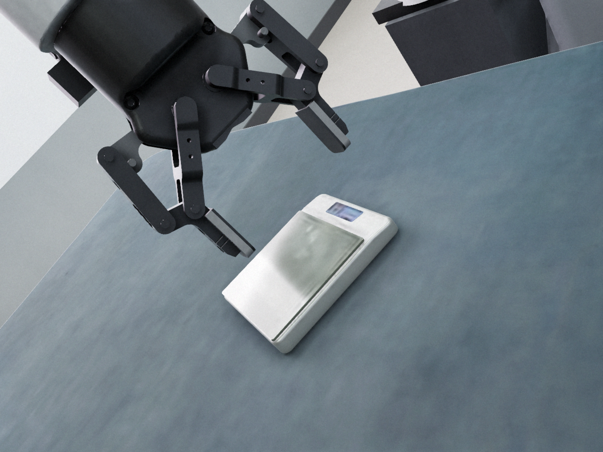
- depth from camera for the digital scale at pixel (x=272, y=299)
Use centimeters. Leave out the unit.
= 43.7
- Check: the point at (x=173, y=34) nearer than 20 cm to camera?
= No
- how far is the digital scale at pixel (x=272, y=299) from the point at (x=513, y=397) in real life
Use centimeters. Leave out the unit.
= 19.9
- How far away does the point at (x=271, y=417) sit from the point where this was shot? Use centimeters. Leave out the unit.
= 37.9
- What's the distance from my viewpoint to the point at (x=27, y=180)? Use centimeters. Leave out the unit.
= 201.8
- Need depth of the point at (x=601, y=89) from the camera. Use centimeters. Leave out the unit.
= 40.7
